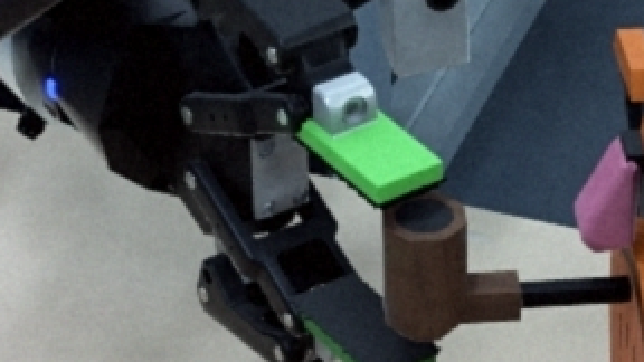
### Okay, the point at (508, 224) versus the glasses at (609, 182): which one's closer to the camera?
glasses at (609, 182)

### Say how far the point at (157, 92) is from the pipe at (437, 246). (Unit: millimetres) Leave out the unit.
134

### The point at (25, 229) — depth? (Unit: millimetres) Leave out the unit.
933

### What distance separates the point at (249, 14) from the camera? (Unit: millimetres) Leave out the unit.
695

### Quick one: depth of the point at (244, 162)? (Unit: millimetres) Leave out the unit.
737

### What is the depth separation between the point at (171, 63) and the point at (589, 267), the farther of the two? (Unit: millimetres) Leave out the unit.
149

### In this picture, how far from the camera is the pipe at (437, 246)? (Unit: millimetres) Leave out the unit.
674

